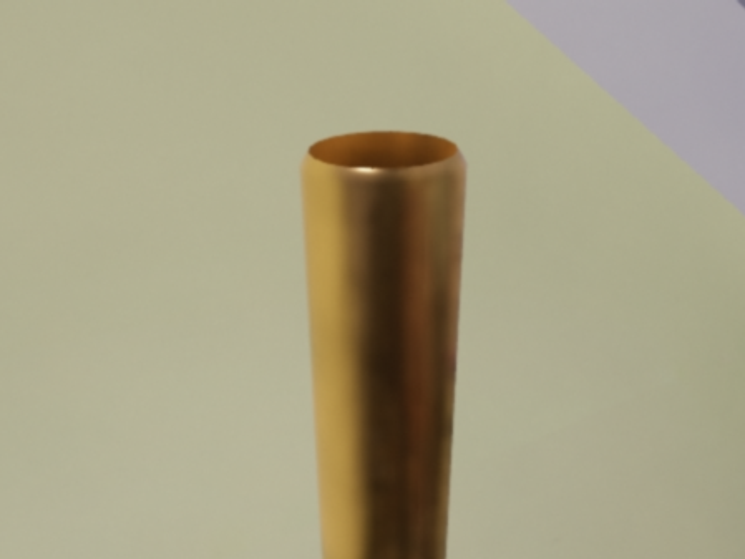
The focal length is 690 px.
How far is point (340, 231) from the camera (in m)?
0.05
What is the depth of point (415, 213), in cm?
4.7
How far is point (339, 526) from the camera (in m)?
0.06
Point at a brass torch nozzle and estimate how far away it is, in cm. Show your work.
Pixel: (365, 377)
Edges: (310, 364), (455, 364)
Span in the image = 455 - 310 = 145 px
Actual span ≈ 1.2 cm
Depth = focal length × actual span / span in the image = 690 × 1.2 / 145 = 5.7 cm
